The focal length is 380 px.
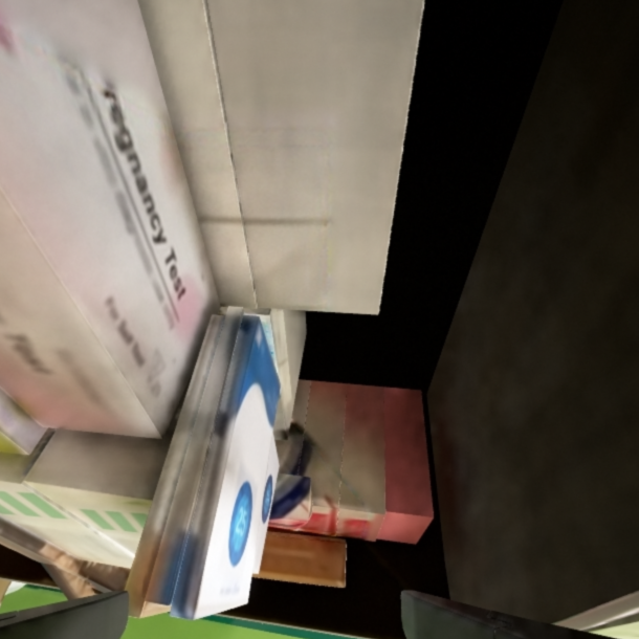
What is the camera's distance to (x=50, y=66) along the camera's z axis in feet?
0.32

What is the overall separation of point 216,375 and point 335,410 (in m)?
0.26

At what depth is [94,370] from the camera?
5.26 inches

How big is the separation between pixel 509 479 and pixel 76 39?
1.031 ft

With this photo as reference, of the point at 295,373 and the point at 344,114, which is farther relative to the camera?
the point at 295,373

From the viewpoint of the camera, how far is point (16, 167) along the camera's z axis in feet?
0.29

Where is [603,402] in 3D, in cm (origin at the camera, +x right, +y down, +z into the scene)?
(12.8, 3.8, 17.7)

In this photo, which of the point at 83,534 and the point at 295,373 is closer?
the point at 83,534

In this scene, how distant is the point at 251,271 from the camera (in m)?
0.22

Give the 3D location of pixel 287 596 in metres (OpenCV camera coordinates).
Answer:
(-0.032, 0.276, 0.357)

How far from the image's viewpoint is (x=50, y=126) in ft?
0.32

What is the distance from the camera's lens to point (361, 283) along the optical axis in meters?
0.22

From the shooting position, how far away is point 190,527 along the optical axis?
138mm

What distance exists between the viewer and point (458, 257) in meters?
0.39

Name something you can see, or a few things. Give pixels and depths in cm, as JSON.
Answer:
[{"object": "white carton", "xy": [299, 63], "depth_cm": 15.0}, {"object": "container", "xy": [299, 509], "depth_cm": 32.0}, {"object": "long brown block", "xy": [292, 563], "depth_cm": 36.2}]

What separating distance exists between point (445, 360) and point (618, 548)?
0.990 ft

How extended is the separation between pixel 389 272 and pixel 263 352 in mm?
229

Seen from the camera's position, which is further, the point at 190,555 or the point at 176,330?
the point at 176,330
